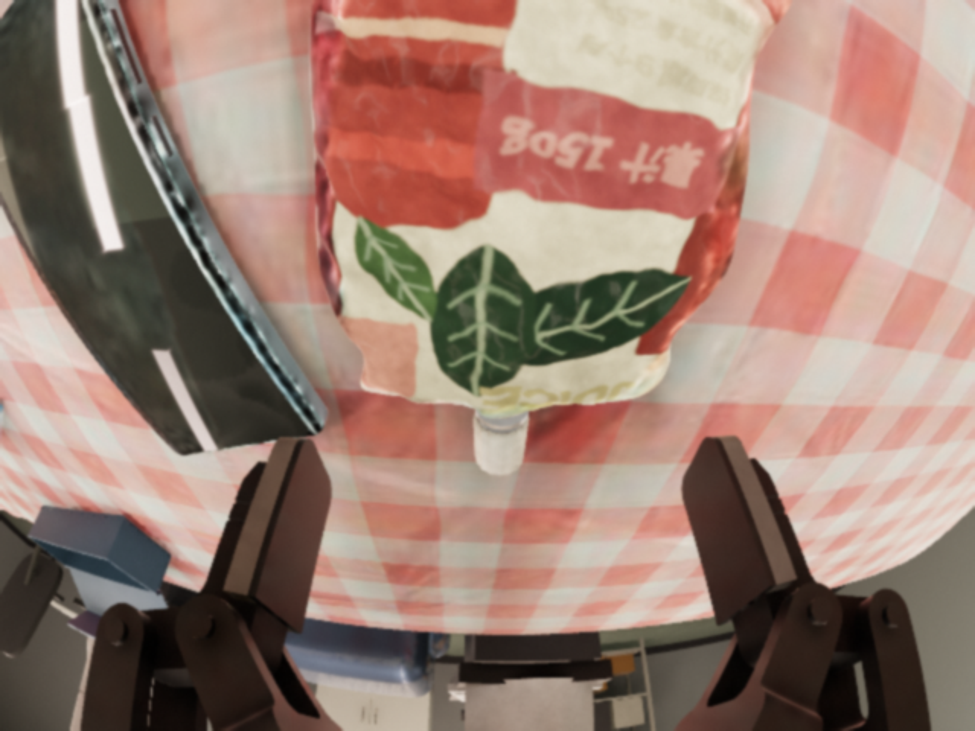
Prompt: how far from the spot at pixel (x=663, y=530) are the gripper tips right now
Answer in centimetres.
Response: 13.1

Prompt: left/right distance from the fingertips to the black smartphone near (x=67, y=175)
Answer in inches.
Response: 4.4 to the left

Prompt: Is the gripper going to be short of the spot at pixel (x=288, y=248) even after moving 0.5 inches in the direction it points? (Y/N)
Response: Y

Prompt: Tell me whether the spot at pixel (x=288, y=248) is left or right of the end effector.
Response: left

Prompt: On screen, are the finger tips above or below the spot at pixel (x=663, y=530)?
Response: above

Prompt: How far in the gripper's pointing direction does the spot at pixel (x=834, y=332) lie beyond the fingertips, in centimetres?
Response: 2.8

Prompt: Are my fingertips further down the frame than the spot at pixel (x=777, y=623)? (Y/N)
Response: N

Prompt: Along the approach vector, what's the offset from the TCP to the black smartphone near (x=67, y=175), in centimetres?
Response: 1.9

